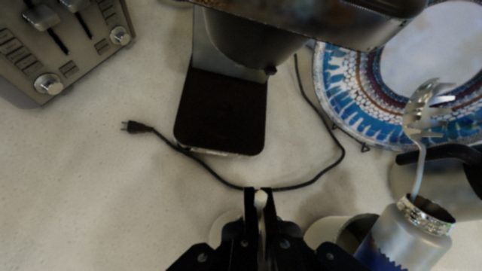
Robot, how far are your fingertips from the black power cord at column 140, row 127?
=> approx. 0.309m
For alignment with the slotted metal pasta spoon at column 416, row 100, is a rightward move of the end effector required?
=> yep
I want to know how far the slotted metal pasta spoon is from the camera.
=> approx. 0.294m
Up or down relative to the camera picture to get the arm pointing at the slotted metal pasta spoon?
=> up
